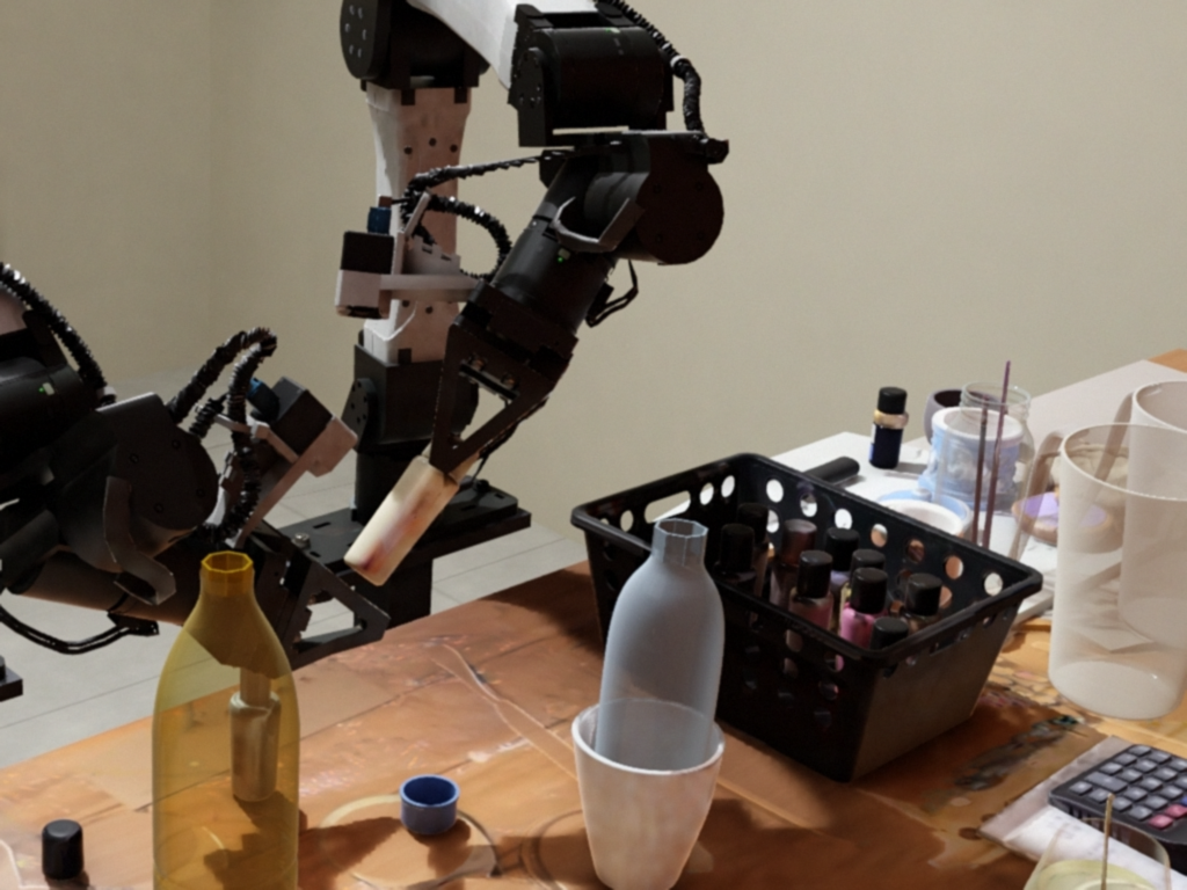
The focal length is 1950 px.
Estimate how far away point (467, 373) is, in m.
1.14
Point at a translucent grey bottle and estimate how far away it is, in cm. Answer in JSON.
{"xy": [664, 697], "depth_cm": 102.4}
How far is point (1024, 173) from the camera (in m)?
2.64
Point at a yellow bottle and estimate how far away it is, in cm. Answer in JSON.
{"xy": [218, 815], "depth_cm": 89.1}
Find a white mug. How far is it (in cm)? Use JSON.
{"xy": [625, 822], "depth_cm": 104.0}
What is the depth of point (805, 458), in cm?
166.2
